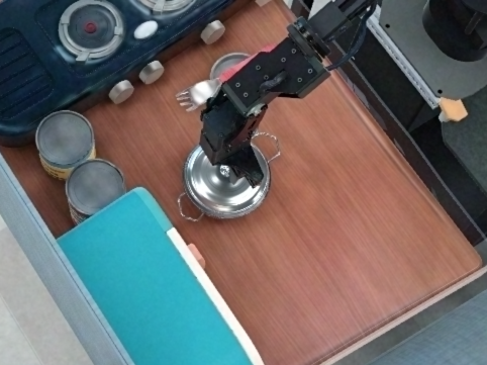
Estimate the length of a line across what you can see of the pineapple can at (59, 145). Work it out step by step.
True size ≈ 6.9 cm
Opposite edges: (41, 160), (89, 122)
Size in the image = √((89 − 41)² + (160 − 122)²) = 61 px
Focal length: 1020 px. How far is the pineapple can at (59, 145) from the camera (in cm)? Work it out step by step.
Distance from the camera = focal length × true size / size in the image = 1020 × 6.9 / 61 = 115.4 cm
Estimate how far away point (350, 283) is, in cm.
113.5
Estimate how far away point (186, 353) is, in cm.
96.0
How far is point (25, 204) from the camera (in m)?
0.851
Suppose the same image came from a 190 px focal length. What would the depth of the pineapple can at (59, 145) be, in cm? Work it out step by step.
Distance from the camera = focal length × true size / size in the image = 190 × 6.9 / 61 = 21.5 cm
